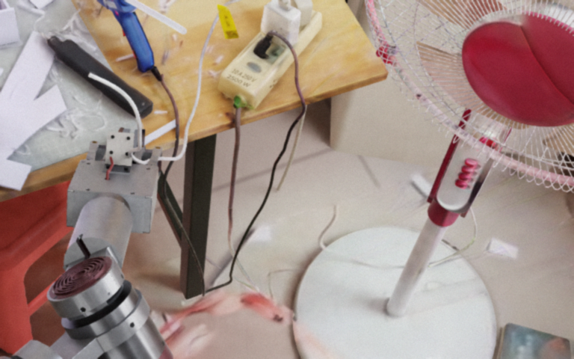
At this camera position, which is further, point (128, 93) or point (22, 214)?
point (22, 214)

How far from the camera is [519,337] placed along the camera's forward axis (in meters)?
1.851

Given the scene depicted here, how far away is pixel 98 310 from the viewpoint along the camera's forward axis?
2.563 ft

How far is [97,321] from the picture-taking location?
0.780 meters

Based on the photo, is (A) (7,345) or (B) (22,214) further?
(A) (7,345)

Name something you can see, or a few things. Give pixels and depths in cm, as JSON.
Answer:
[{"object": "blue hot glue gun", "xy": [138, 46], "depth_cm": 118.2}, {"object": "electric fan", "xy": [507, 83], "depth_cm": 98.3}, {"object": "grey cutting mat", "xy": [43, 155], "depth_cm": 112.6}, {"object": "beige power strip", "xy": [268, 63], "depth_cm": 120.0}, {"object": "small white strip", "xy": [171, 124], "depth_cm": 116.9}, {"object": "dark power cable", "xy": [216, 287], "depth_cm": 155.0}]

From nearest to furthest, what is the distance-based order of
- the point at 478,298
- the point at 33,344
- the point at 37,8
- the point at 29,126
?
the point at 33,344
the point at 29,126
the point at 37,8
the point at 478,298

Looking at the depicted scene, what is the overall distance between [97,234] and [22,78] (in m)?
0.408

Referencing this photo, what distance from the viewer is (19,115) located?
1146 mm

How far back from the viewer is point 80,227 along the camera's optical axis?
85.9cm

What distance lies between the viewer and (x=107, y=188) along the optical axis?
94.2 centimetres

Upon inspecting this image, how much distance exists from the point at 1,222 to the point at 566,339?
106.7cm

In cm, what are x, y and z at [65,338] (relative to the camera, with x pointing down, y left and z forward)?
(13.2, 18.4, 80.6)

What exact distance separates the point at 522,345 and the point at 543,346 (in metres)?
0.041

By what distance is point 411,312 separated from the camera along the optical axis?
1.825 meters

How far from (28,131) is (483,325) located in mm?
1039

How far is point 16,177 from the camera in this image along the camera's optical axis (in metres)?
1.101

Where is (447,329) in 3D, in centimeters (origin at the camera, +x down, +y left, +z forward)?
(28.2, -30.2, 182.5)
